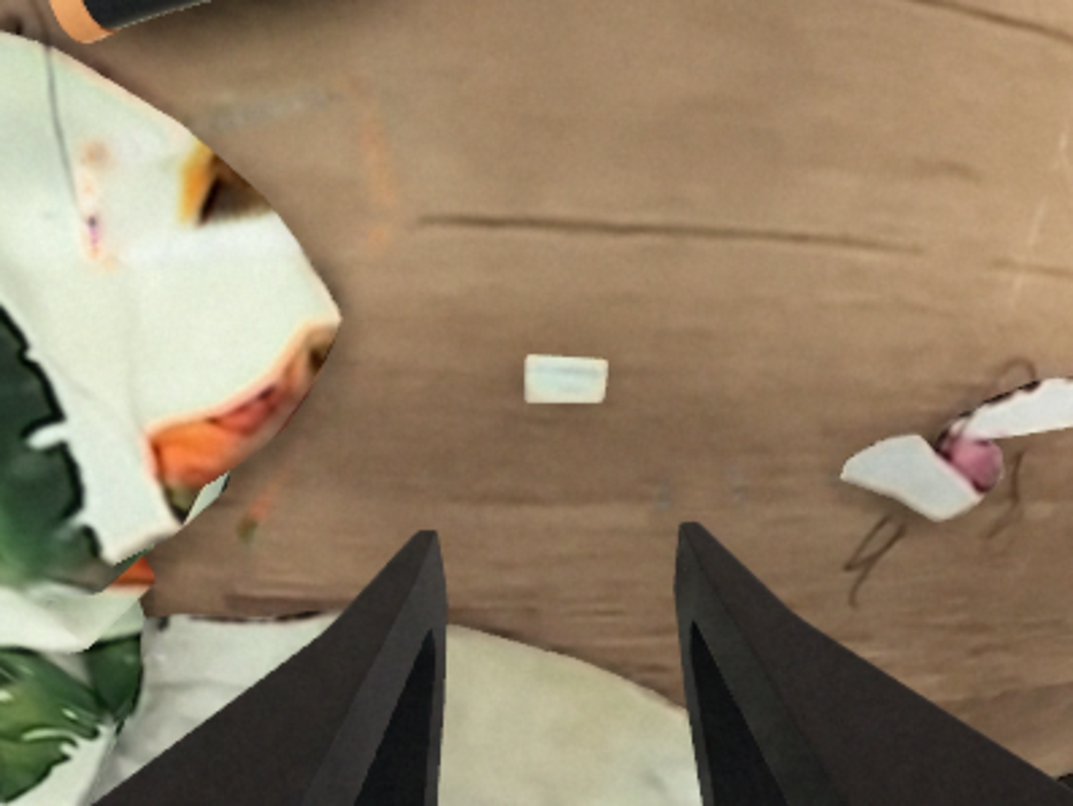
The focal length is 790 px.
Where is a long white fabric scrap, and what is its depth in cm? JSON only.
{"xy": [971, 463], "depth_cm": 16.6}
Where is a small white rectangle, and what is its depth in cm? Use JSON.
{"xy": [574, 374], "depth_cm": 15.3}
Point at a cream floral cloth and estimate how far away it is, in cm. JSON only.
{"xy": [4, 317], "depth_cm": 11.8}
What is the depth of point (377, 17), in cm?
11.6
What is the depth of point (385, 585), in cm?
9.3
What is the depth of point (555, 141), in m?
0.13
